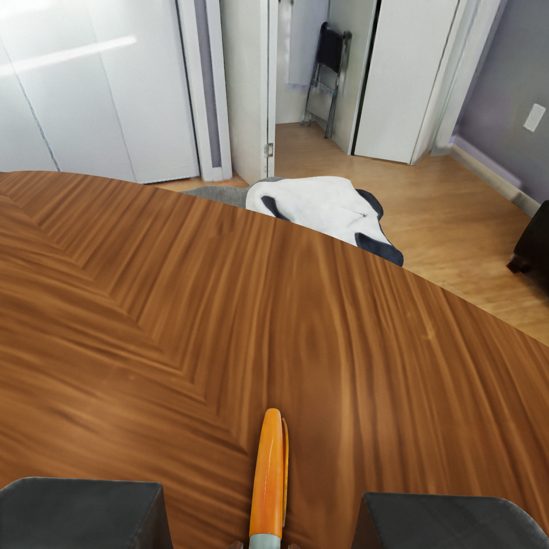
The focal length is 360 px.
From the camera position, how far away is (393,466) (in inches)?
6.37

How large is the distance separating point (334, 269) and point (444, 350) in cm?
8.7

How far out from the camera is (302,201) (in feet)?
3.418

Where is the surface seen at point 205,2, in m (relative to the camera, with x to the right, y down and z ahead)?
(-0.308, -1.216, 1.592)

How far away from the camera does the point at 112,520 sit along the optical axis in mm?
39

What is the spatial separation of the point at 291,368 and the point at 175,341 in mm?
69

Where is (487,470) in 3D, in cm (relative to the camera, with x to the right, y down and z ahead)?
(9.7, 8.9, 16.2)

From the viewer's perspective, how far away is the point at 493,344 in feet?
0.697

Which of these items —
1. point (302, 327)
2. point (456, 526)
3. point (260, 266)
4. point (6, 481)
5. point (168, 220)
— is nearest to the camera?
point (456, 526)

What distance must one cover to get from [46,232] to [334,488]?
0.860ft

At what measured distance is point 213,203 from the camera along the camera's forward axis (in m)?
0.308

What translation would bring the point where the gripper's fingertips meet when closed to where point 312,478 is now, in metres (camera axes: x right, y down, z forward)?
(0.020, -0.013, 0.026)

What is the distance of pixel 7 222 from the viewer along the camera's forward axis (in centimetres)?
27.8

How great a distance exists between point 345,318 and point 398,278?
5.7 cm

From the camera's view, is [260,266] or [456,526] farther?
[260,266]

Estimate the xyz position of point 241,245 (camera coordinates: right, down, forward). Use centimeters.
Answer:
(-2.5, -2.2, 26.9)

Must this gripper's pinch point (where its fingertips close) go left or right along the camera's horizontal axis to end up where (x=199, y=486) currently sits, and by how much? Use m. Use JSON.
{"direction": "left", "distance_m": 0.029}

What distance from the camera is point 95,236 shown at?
0.269 meters

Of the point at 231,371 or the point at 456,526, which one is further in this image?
the point at 231,371

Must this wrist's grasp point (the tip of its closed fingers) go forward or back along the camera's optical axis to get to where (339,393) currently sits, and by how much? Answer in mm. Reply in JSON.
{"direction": "forward", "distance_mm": 55}

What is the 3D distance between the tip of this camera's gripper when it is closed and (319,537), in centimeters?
2.4

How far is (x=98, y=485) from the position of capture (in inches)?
1.71

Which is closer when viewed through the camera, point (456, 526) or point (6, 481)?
point (456, 526)

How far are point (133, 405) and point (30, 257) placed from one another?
0.483 ft

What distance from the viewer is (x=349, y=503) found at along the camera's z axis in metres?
0.151

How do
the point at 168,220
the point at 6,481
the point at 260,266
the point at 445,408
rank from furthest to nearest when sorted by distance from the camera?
the point at 168,220, the point at 260,266, the point at 445,408, the point at 6,481

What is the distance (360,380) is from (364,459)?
4.0 centimetres
